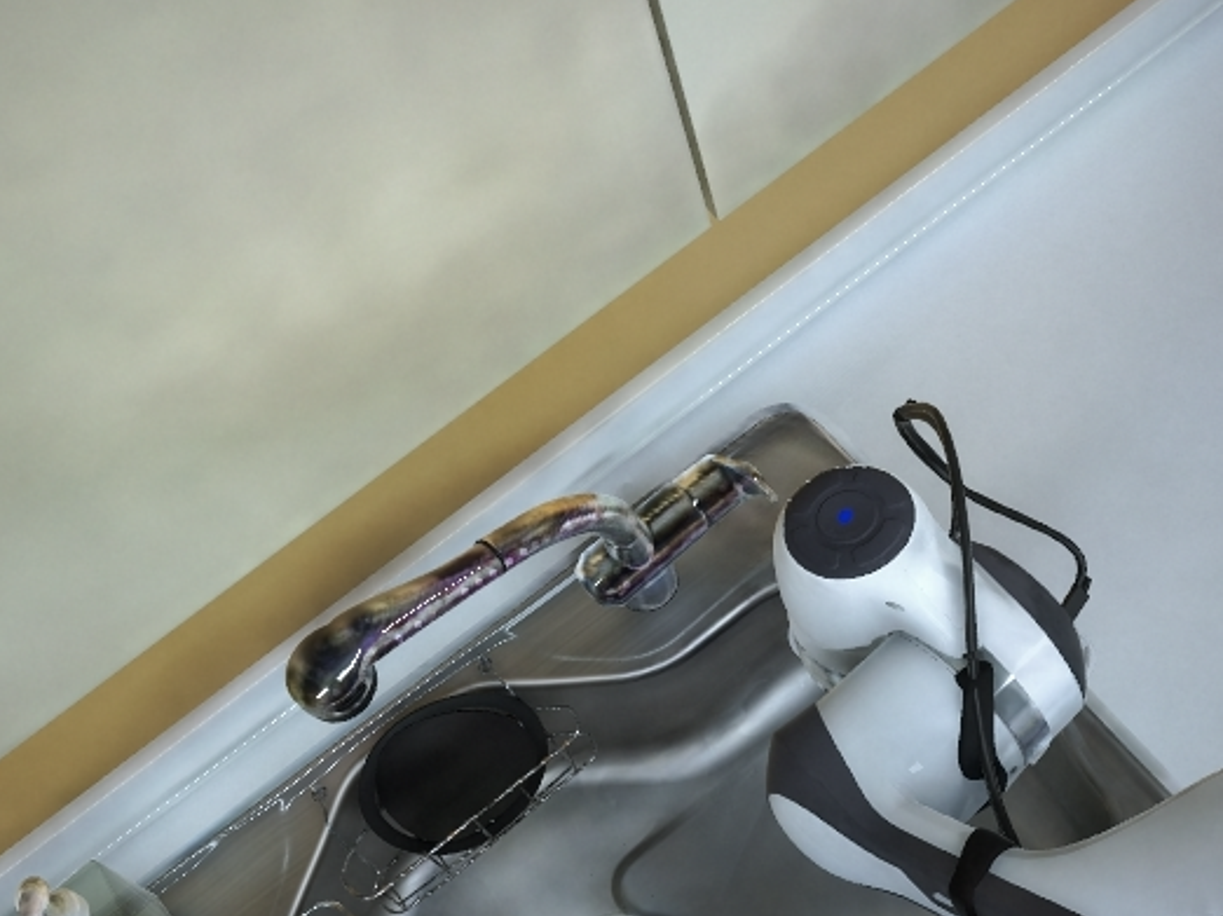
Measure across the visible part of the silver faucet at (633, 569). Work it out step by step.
Physical size ≈ 10.5 cm
Edge pixels: (595, 601), (702, 514)
Size in the image = √((702 − 595)² + (601 − 514)²) = 138 px
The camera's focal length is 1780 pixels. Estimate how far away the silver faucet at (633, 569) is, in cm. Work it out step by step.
Depth = focal length × physical size ÷ size in the image = 1780 × 10.5 ÷ 138 = 135.4 cm
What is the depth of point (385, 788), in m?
1.418
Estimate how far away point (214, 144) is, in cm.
53.6
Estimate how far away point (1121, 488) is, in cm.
134.2
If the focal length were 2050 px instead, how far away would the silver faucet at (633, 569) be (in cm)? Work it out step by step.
Depth = focal length × physical size ÷ size in the image = 2050 × 10.5 ÷ 138 = 156.0 cm
